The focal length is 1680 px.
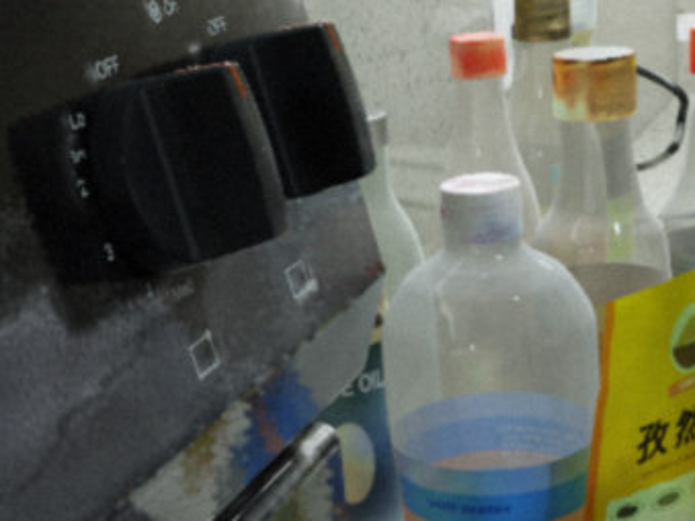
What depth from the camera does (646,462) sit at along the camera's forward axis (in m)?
0.715

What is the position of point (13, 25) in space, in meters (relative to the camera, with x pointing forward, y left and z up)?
(0.422, 0.083, 0.058)

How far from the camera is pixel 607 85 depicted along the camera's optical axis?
2.477ft

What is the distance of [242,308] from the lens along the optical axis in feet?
1.633

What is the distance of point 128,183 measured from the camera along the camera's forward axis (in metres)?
0.436

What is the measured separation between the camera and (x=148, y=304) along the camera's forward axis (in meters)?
0.451

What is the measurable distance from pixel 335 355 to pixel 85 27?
0.164 metres

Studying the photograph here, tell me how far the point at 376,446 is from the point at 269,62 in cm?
33.3

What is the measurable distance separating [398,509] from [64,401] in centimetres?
43.5

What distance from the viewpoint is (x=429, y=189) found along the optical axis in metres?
1.094

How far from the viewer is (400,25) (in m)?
1.032

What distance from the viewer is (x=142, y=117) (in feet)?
1.456

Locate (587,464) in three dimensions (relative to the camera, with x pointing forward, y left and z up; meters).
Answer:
(0.734, -0.106, -0.090)
